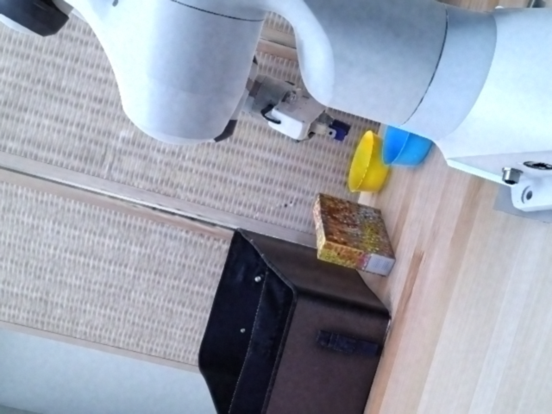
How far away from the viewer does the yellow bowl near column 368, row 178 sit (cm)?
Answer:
From the lens, the yellow bowl near column 368, row 178 is about 96.0 cm away.
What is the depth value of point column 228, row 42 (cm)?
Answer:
Relative to the camera, point column 228, row 42 sits at a depth of 42.8 cm.
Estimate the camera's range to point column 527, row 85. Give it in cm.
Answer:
Along the camera's viewing axis, point column 527, row 85 is 39.4 cm out.
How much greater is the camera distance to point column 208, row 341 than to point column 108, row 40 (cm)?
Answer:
The depth of point column 208, row 341 minus the depth of point column 108, row 40 comes out to 68.6 cm.
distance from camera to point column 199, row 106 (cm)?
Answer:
The distance from the camera to point column 199, row 106 is 44.8 cm.
